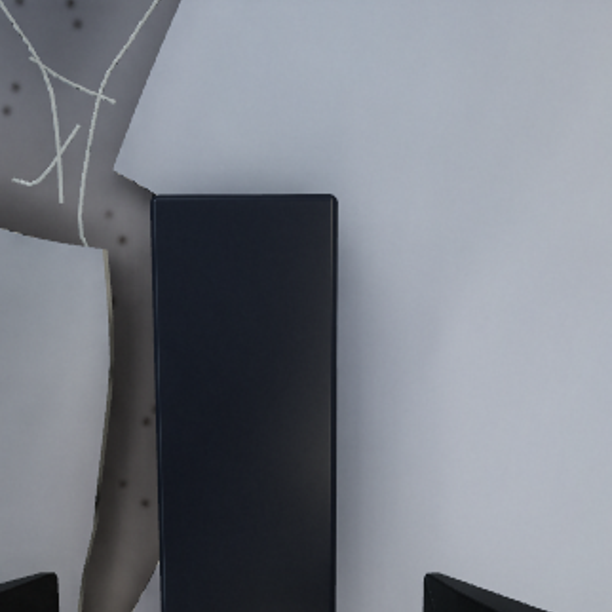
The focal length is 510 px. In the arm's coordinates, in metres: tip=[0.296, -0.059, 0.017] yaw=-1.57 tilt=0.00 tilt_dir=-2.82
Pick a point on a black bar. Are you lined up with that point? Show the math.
Black bar: at (229, 588)
Spot straight below the gripper: (244, 579)
Offset right in the image ≈ -0.003 m
Offset up in the image ≈ -0.001 m
Image right, in the arm's axes = (cos(yaw), sin(yaw)) = (cos(-1.57), sin(-1.57)) = (0.001, -1.000)
Image up, in the arm's axes = (-sin(yaw), cos(yaw)) = (1.000, 0.001)
Move = offset right · image right + offset up · image up = -0.003 · (0.001, -1.000) + (-0.001) · (1.000, 0.001) = (-0.001, 0.003) m
New position = tip + move = (0.296, -0.059) + (-0.001, 0.003) = (0.295, -0.056) m
Distance to move = √((-0.001)² + 0.003²) = 0.003 m
Lined up (within 0.02 m)? 0.003 < 0.02, so yes
